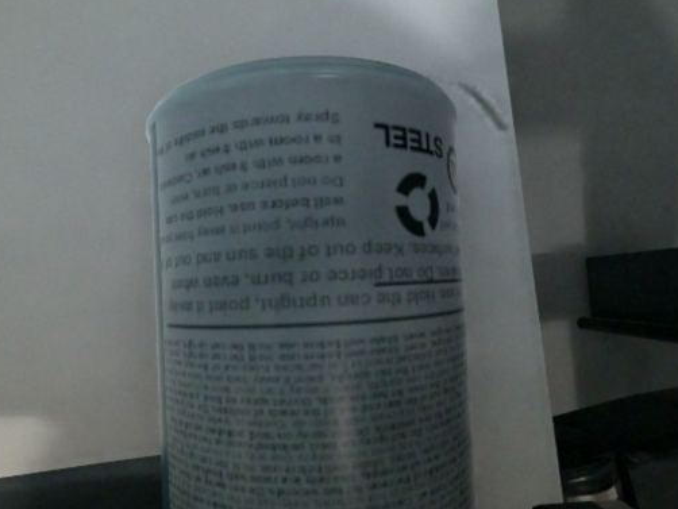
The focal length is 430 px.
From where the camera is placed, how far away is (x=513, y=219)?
0.136 meters

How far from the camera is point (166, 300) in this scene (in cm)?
7.4

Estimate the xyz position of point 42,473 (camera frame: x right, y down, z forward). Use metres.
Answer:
(-0.087, 0.064, 0.118)

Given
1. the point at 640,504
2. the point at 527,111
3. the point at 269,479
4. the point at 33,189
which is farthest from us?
the point at 527,111

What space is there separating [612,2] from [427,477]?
1212 millimetres

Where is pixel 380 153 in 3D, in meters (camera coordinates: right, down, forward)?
(0.006, -0.016, 0.069)

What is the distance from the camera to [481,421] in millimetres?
131

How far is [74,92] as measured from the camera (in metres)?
0.128

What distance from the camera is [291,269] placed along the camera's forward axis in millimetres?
64

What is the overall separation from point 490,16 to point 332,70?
99mm

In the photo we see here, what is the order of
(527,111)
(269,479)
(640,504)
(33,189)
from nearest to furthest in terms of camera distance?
(269,479)
(33,189)
(640,504)
(527,111)

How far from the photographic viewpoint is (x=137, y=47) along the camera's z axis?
0.430ft

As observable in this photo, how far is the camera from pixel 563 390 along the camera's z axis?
909 millimetres

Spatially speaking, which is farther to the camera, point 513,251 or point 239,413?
point 513,251

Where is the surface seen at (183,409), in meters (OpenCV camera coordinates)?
(-0.026, 0.026, 0.069)

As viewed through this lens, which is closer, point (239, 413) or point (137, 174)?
point (239, 413)

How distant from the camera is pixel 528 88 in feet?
3.130

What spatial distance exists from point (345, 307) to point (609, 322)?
36.18 inches

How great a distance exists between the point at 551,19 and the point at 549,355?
70.3 centimetres

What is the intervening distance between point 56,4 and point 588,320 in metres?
0.974

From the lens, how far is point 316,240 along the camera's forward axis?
0.065m

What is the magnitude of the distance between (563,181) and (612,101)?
0.651ft
